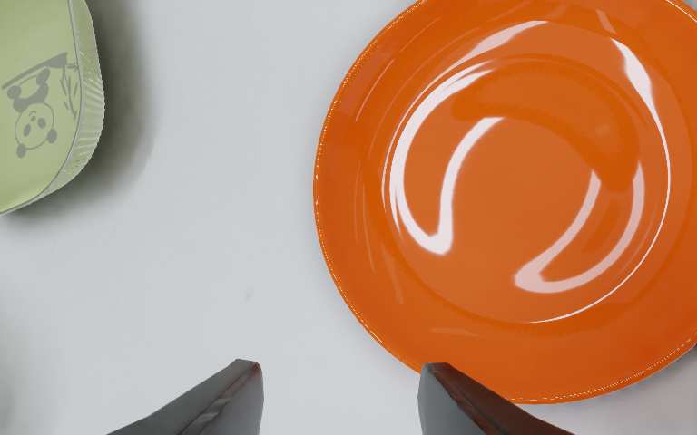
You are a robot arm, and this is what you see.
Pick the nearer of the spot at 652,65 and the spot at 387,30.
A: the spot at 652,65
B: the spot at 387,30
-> A: the spot at 652,65
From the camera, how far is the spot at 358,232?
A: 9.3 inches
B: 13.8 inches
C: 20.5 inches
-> A: 9.3 inches
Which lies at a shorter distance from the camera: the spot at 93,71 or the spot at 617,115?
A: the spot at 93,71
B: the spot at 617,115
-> B: the spot at 617,115
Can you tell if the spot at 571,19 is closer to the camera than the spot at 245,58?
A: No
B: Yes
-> B: Yes
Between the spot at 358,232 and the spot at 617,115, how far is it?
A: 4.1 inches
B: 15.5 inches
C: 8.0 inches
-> A: 4.1 inches
